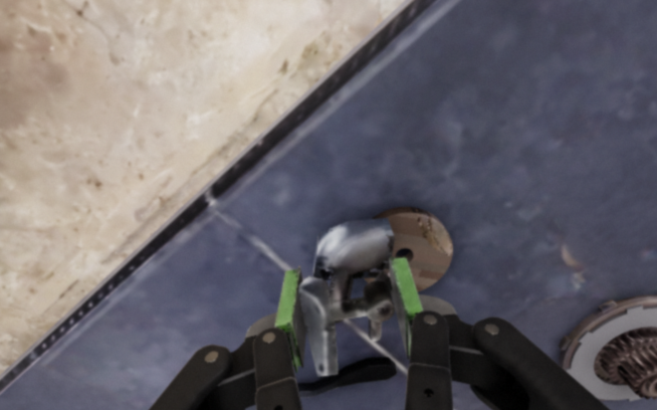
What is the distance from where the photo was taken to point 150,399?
296 millimetres

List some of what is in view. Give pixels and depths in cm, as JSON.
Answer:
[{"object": "grey metal mechanism", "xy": [363, 259], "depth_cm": 17.9}, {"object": "black handled wire brush", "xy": [362, 369], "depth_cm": 26.6}]

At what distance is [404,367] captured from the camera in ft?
0.91

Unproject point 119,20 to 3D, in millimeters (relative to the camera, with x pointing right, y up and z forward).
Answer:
(-206, 184, 332)

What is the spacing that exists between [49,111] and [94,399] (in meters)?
0.30

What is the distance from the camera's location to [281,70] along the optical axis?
13.72 inches

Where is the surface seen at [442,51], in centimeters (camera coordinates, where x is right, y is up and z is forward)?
(6.2, 8.4, 17.7)

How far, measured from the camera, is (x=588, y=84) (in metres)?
0.18

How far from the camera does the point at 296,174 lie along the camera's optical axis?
208 mm

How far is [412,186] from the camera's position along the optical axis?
210 millimetres

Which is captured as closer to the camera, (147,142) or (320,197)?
(320,197)

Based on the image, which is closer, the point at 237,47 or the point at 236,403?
the point at 236,403

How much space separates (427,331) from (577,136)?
0.17m

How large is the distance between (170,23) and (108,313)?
0.898 ft

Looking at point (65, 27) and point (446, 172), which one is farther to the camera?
point (65, 27)

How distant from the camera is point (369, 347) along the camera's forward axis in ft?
0.88

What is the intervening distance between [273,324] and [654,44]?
9.59 inches

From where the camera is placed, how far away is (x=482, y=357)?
0.11 meters
